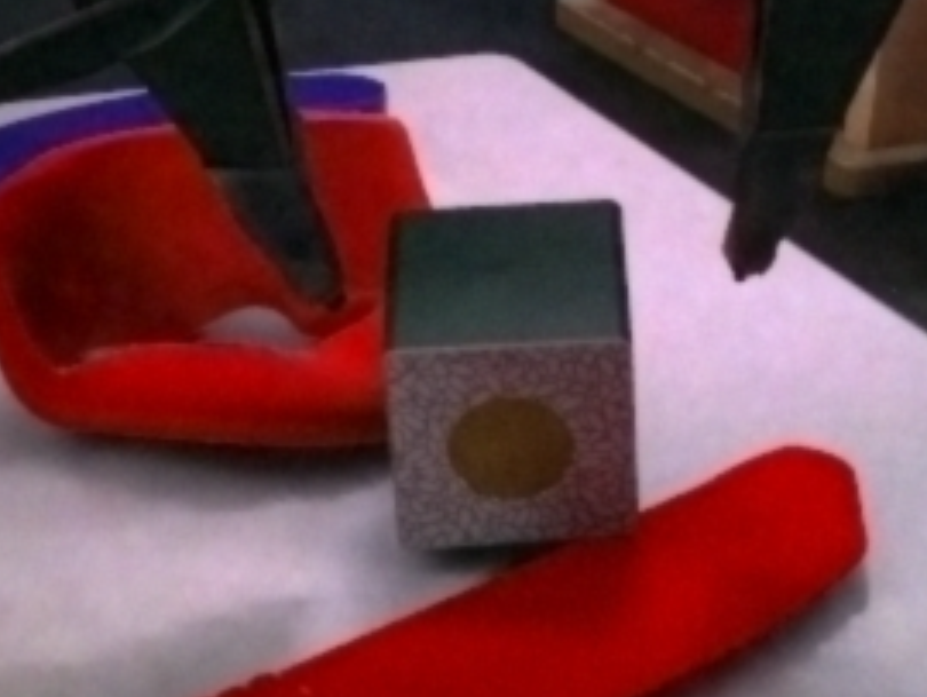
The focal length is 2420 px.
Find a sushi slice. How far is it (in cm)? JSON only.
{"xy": [513, 406], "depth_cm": 35.5}
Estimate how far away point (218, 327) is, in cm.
45.8
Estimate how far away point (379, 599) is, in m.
0.37
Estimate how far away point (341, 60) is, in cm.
62.5
